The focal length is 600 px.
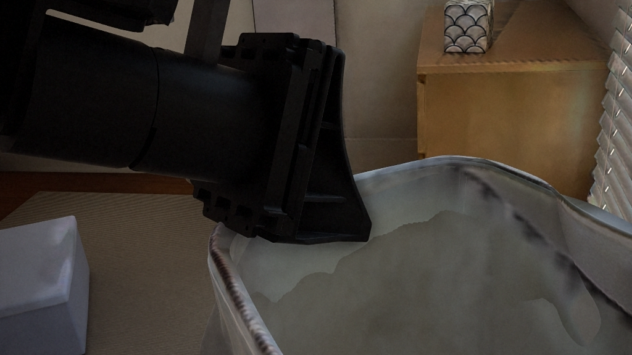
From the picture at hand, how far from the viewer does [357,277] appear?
1.221ft

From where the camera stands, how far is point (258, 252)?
32.1 cm

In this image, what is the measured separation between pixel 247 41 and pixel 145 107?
91 millimetres

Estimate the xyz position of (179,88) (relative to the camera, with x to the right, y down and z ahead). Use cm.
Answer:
(-5.7, -3.7, 24.9)

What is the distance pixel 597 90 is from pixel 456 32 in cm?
38.1

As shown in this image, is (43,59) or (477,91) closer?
(43,59)

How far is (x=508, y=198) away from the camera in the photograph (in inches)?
13.71

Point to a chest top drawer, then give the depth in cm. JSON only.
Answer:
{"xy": [421, 106], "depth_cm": 157.0}

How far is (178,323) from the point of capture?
6.093ft

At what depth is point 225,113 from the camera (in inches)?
10.34

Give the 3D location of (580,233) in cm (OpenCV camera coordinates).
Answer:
(13.4, 2.9, 30.3)

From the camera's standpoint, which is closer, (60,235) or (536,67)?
(536,67)

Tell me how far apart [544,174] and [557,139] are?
0.102m

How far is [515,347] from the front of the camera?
1.227 feet

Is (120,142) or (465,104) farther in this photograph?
(465,104)

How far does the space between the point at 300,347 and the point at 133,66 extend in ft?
0.667

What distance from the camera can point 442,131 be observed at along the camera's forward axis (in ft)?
5.212

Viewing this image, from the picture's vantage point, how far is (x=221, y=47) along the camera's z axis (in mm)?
321
